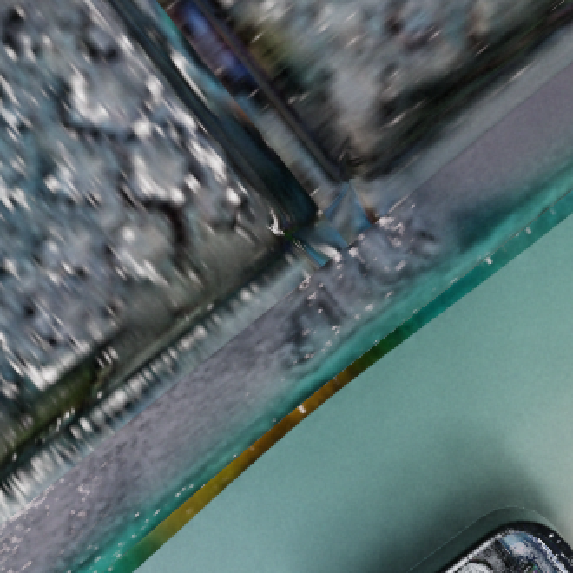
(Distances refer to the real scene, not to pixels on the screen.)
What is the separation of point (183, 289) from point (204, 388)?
11 mm

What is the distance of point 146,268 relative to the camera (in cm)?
13.9

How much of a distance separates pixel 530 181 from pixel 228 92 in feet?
0.10

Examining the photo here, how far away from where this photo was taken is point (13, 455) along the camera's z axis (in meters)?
0.14

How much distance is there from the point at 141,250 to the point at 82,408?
0.02 meters

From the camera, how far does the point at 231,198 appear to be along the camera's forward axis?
0.14m

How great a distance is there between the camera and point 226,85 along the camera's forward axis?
130mm

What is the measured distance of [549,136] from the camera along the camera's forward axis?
0.13 m

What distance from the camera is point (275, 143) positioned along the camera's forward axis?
0.430 ft

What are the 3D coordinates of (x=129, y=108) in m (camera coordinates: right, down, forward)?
(-0.015, -0.017, 0.136)

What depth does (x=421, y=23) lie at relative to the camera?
0.14m

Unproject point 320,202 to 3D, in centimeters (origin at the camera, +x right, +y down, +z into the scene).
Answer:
(0.3, -0.8, 13.2)

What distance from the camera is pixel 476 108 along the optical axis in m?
0.13

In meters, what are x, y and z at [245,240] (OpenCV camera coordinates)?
(-0.004, -0.004, 0.139)

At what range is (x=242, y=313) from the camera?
0.439 feet

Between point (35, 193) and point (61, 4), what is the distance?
1.8 centimetres
